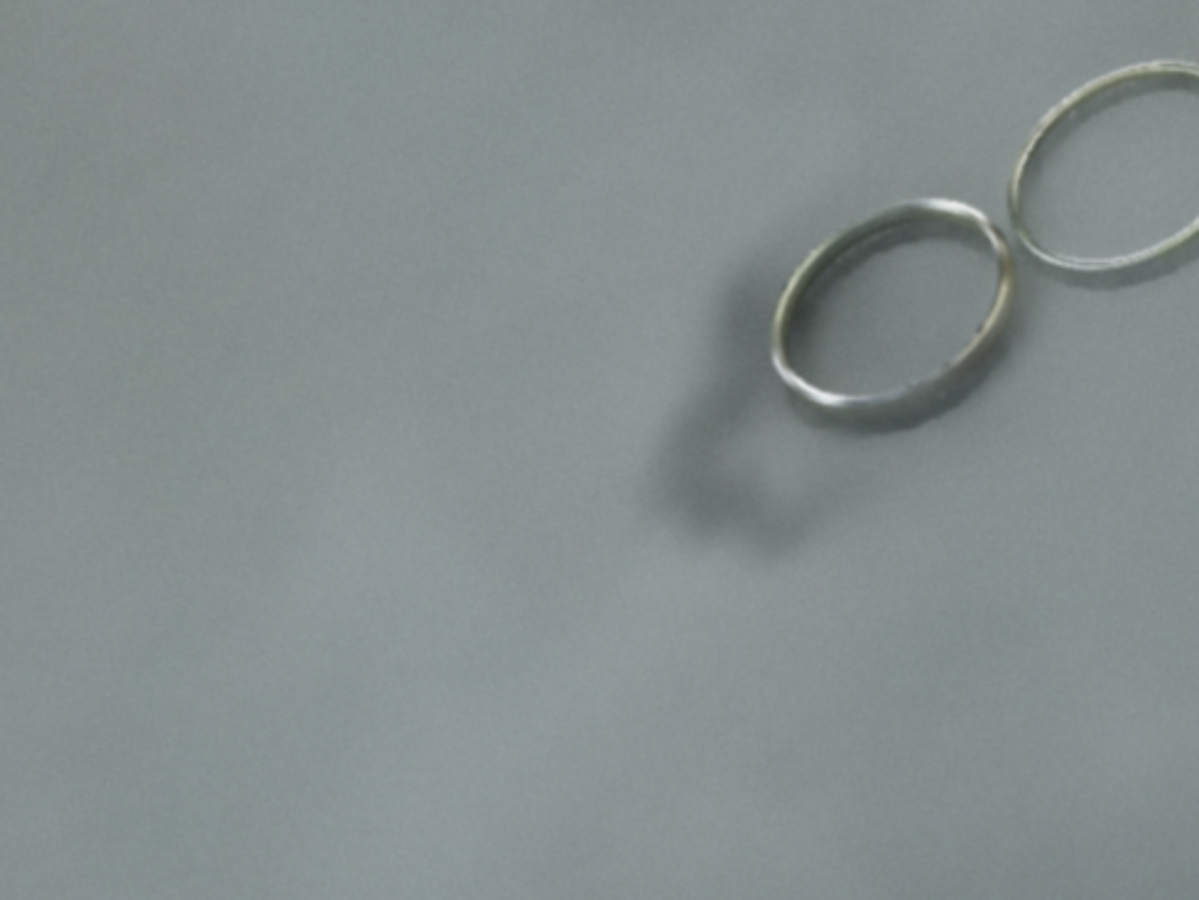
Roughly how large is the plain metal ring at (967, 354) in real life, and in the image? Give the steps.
Actual size ≈ 2.0 cm
Edges: (801, 400), (985, 217)
Size in pixels = √((985 - 801)² + (400 - 217)²) = 260 px
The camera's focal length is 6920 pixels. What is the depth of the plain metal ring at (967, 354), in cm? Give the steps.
Depth = focal length · actual size / size in pixels = 6920 · 2.0 / 260 = 53.2 cm
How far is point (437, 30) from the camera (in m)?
0.56
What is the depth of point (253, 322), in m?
0.55
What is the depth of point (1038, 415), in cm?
50.7
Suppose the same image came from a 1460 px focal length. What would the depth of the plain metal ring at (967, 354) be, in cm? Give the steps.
Depth = focal length · actual size / size in pixels = 1460 · 2.0 / 260 = 11.2 cm
